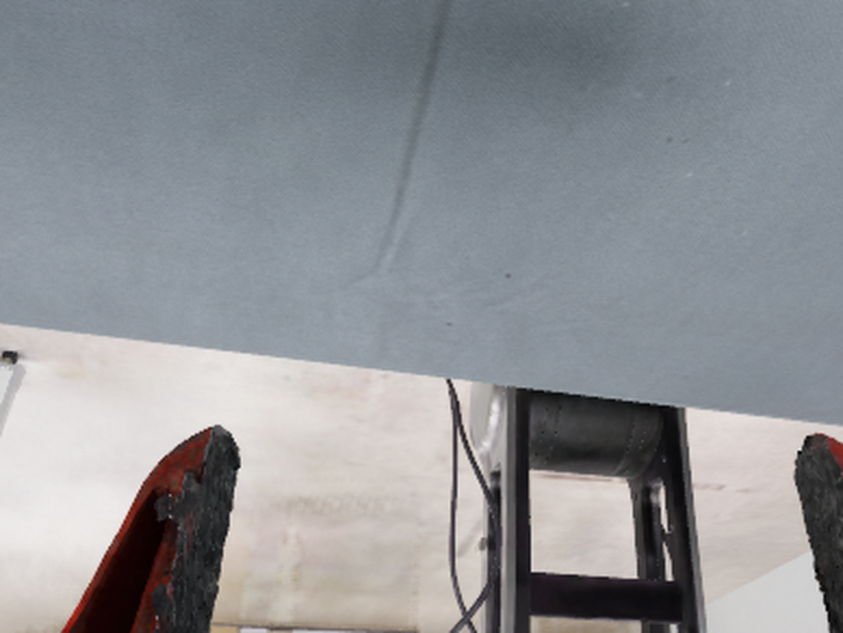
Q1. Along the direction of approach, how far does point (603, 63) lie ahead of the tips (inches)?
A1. Approx. 4.9 in

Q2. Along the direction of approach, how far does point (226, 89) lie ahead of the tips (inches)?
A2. Approx. 4.8 in

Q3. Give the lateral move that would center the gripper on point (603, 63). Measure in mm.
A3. Right 23 mm

